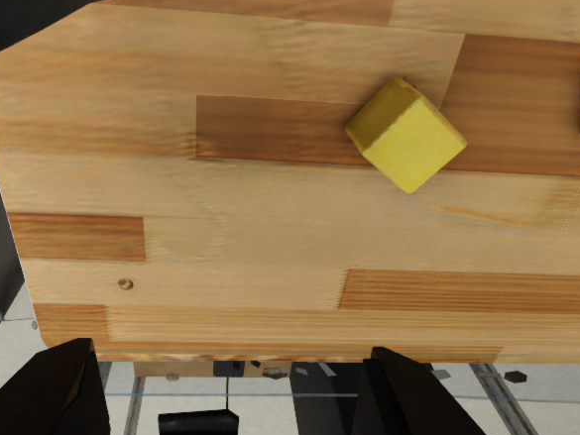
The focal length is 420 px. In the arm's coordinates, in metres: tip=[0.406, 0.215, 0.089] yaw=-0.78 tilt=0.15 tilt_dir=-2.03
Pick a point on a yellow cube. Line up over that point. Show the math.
Yellow cube: pixel (423, 144)
Spot straight below the gripper: (225, 153)
Error right in the image: about 0.076 m
Error up in the image: about 0.015 m
Image right, in the arm's axes = (cos(yaw), sin(yaw)) = (cos(-0.78), sin(-0.78)) = (0.711, -0.703)
Image up, in the arm's axes = (-sin(yaw), cos(yaw)) = (0.703, 0.711)
Move = error right * image right + error up * image up = 0.076 * (0.711, -0.703) + 0.015 * (0.703, 0.711) = (0.065, -0.043) m
Goal = tip + move = (0.406, 0.215) + (0.065, -0.043) = (0.471, 0.172) m
Distance to move = sqrt(0.065^2 + (-0.043)^2) = 0.078 m
Already lined up (within 0.02 m)? 0.078 >= 0.02, so no
